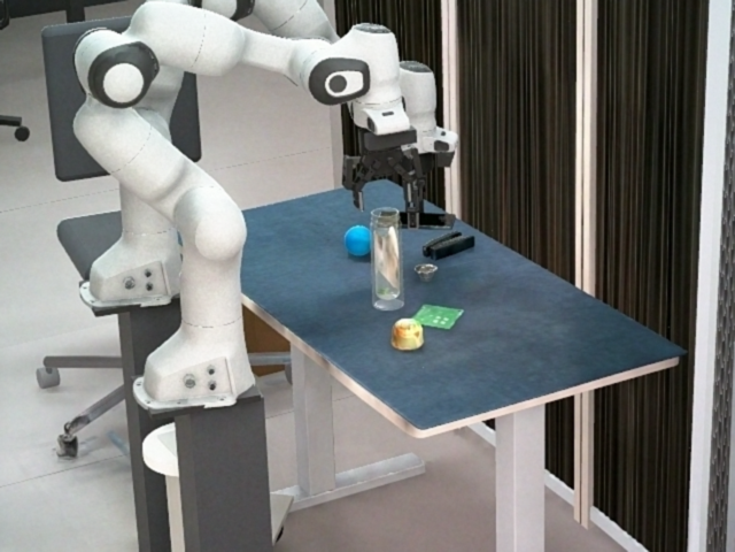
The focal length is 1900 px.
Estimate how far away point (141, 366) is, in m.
3.928
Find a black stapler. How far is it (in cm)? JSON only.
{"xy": [445, 246], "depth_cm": 405.7}
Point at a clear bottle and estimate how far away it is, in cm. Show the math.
Location: (381, 263)
Edge pixels: (385, 207), (388, 310)
Size in the image = √((388 - 385)² + (310 - 207)²) = 103 px
Real size ≈ 20.8 cm
Distance = focal length × real size / size in the image = 1900 × 20.8 / 103 = 383.7 cm
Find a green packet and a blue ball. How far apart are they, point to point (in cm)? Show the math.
Green packet: pixel (443, 313), depth ≈ 378.0 cm
Blue ball: pixel (356, 239), depth ≈ 405.5 cm
Difference in the image plane ≈ 23.2 cm
Depth difference = 405.5 - 378.0 = 27.5 cm
Straight-line distance = √(difference in the image plane² + depth difference²) = √(23.2² + 27.5²) = 36.0 cm
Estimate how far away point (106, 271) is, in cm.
386.1
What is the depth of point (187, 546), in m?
3.664
